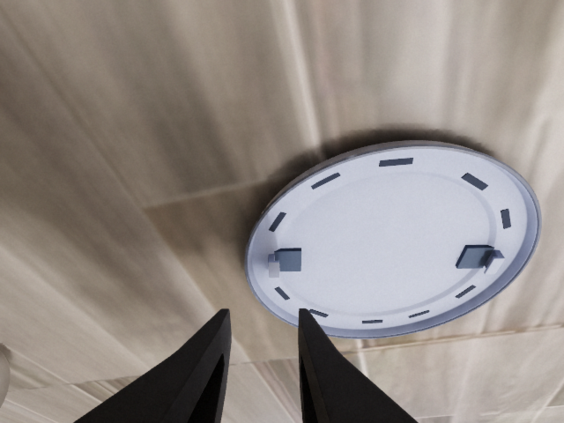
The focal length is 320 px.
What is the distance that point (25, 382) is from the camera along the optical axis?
22.6 cm

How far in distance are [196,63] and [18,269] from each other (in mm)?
129

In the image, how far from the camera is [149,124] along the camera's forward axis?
99mm

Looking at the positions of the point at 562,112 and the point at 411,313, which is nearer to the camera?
the point at 562,112

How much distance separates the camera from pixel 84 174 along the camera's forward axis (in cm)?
11.1

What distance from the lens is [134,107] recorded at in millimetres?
95

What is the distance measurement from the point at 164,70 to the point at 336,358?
0.285 ft

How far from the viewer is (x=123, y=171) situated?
11.0 centimetres

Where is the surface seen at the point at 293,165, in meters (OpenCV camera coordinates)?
(0.004, -0.016, 0.108)

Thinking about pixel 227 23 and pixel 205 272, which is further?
pixel 205 272

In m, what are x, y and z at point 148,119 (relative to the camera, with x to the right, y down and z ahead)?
(-0.040, -0.028, 0.098)

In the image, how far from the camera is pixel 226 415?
0.270m

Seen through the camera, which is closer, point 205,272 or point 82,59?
point 82,59

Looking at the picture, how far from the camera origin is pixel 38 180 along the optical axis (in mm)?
112

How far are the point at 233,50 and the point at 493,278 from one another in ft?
0.454

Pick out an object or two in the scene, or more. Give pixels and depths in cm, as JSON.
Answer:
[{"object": "round plastic cap", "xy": [458, 240], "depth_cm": 12.8}]

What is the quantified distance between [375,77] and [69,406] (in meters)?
0.320

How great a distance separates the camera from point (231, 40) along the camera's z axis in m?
0.083
